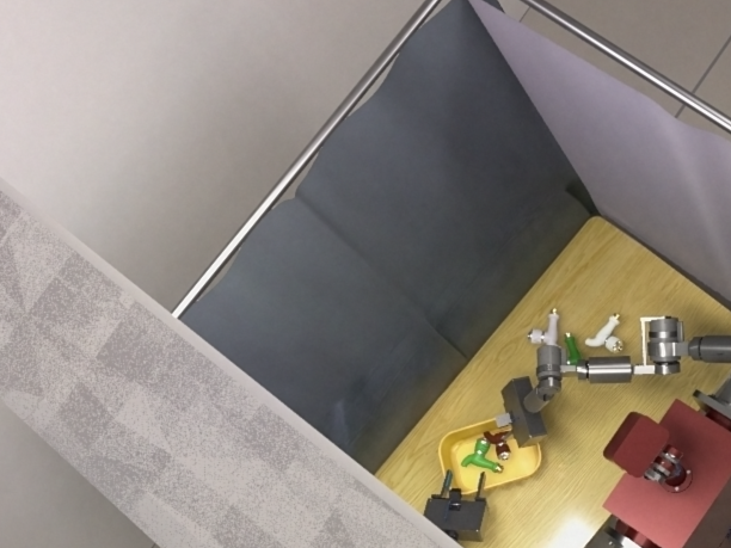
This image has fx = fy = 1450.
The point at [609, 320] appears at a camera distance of 3.51 m.
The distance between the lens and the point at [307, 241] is 2.76 m.
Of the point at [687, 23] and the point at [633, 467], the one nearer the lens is the point at [633, 467].
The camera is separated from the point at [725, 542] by 3.19 m.
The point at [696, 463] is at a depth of 2.84 m.
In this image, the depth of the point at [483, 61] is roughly 2.82 m.
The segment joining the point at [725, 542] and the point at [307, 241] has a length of 1.19 m.
